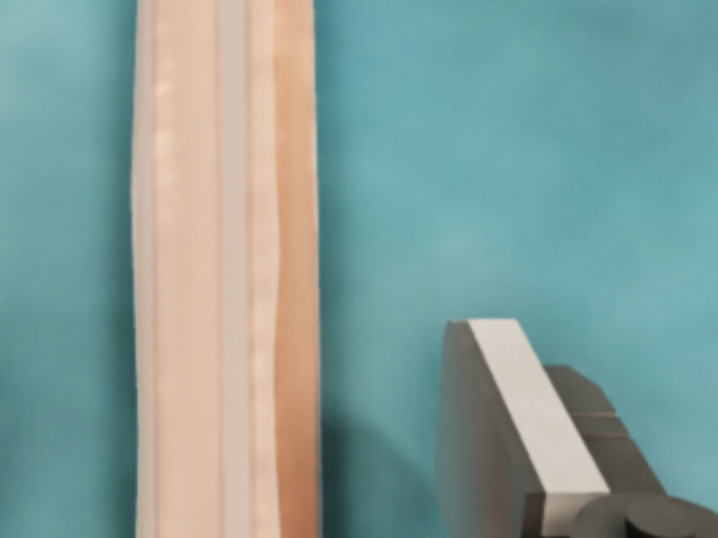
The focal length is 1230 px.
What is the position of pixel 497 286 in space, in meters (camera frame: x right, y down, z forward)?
(0.017, 0.002, 0.152)

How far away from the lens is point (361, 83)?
0.159m

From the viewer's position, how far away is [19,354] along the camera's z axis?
14.3 cm

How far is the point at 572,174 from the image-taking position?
0.517 ft

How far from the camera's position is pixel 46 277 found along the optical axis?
14.7 centimetres

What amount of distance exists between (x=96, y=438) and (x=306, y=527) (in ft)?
0.092

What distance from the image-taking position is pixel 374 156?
156mm

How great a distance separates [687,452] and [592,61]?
5.1cm

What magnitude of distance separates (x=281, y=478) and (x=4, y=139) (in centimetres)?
5.6

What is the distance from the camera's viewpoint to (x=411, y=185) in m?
0.155

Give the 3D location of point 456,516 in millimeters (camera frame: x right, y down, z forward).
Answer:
(10, 25, 124)

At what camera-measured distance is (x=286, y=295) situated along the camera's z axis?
139 mm

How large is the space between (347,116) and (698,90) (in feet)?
0.148

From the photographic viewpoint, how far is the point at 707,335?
0.153m

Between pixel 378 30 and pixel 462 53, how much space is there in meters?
0.011

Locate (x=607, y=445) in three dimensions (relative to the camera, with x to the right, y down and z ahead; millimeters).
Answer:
(22, 16, 112)

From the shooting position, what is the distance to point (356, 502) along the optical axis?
0.466 ft
